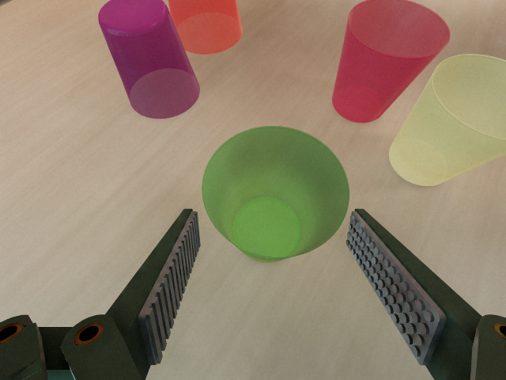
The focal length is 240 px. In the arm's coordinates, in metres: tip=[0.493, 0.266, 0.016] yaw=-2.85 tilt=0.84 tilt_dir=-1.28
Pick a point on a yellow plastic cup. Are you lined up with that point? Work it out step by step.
Yellow plastic cup: pixel (469, 130)
Where the gripper would land if it went straight down: (266, 240)
Gap right in the picture ≈ 0.120 m
Gap up in the picture ≈ 0.049 m
Picture right, in the arm's axes = (cos(yaw), sin(yaw)) = (cos(-2.85), sin(-2.85)) = (-0.958, -0.287)
Picture up, in the arm's axes = (-sin(yaw), cos(yaw)) = (0.287, -0.958)
Move = gap right × picture right + gap up × picture up = 0.120 × (-0.958, -0.287) + 0.049 × (0.287, -0.958) = (-0.101, -0.081) m
New position = tip + move = (0.493, 0.266) + (-0.101, -0.081) = (0.392, 0.185) m
Distance to move = √((-0.101)² + (-0.081)²) = 0.129 m
Lined up (within 0.02 m)? 0.129 ≥ 0.02, so no
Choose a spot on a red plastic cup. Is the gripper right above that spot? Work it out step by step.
Red plastic cup: pixel (371, 83)
Where the gripper would land if it went straight down: (266, 240)
Gap right in the picture ≈ 0.087 m
Gap up in the picture ≈ 0.119 m
Picture right, in the arm's axes = (cos(yaw), sin(yaw)) = (cos(-2.85), sin(-2.85)) = (-0.958, -0.287)
Picture up, in the arm's axes = (-sin(yaw), cos(yaw)) = (0.287, -0.958)
Move = gap right × picture right + gap up × picture up = 0.087 × (-0.958, -0.287) + 0.119 × (0.287, -0.958) = (-0.049, -0.139) m
New position = tip + move = (0.493, 0.266) + (-0.049, -0.139) = (0.444, 0.127) m
Distance to move = √((-0.049)² + (-0.139)²) = 0.147 m
Lined up (within 0.02 m)? 0.147 ≥ 0.02, so no
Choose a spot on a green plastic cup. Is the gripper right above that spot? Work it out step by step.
Green plastic cup: pixel (294, 190)
Where the gripper would land if it went straight down: (266, 240)
Gap right in the picture ≈ 0.021 m
Gap up in the picture ≈ 0.034 m
Picture right, in the arm's axes = (cos(yaw), sin(yaw)) = (cos(-2.85), sin(-2.85)) = (-0.958, -0.287)
Picture up, in the arm's axes = (-sin(yaw), cos(yaw)) = (0.287, -0.958)
Move = gap right × picture right + gap up × picture up = 0.021 × (-0.958, -0.287) + 0.034 × (0.287, -0.958) = (-0.010, -0.039) m
New position = tip + move = (0.493, 0.266) + (-0.010, -0.039) = (0.483, 0.227) m
Distance to move = √((-0.010)² + (-0.039)²) = 0.040 m
Lined up (within 0.02 m)? 0.040 ≥ 0.02, so no
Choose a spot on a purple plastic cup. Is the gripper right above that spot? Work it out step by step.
Purple plastic cup: pixel (147, 25)
Where the gripper would land if it went straight down: (266, 240)
Gap right in the picture ≈ -0.093 m
Gap up in the picture ≈ 0.146 m
Picture right, in the arm's axes = (cos(yaw), sin(yaw)) = (cos(-2.85), sin(-2.85)) = (-0.958, -0.287)
Picture up, in the arm's axes = (-sin(yaw), cos(yaw)) = (0.287, -0.958)
Move = gap right × picture right + gap up × picture up = -0.093 × (-0.958, -0.287) + 0.146 × (0.287, -0.958) = (0.131, -0.113) m
New position = tip + move = (0.493, 0.266) + (0.131, -0.113) = (0.624, 0.153) m
Distance to move = √(0.131² + (-0.113)²) = 0.173 m
Lined up (within 0.02 m)? 0.173 ≥ 0.02, so no
